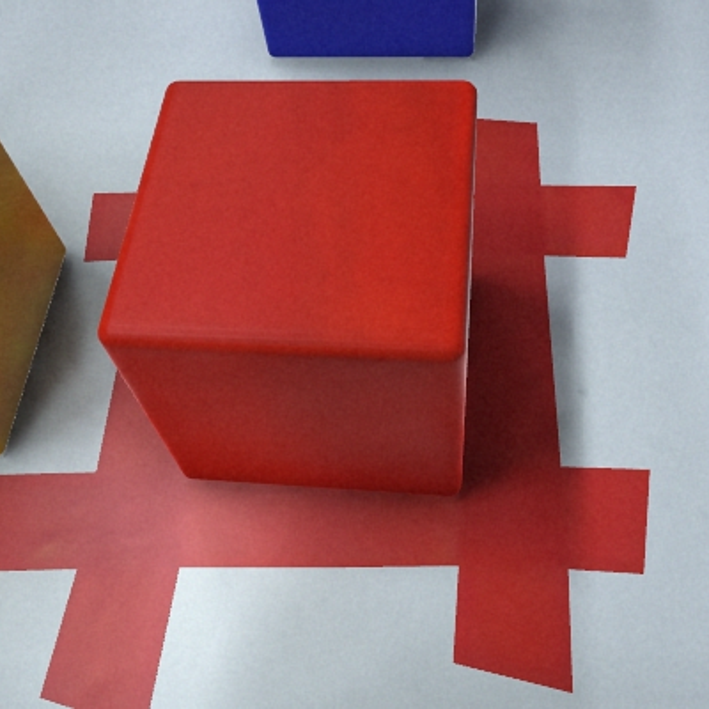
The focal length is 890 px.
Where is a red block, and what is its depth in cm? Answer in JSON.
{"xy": [300, 314], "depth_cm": 11.7}
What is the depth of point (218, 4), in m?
0.23
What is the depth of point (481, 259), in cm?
18.0
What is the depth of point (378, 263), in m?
0.12
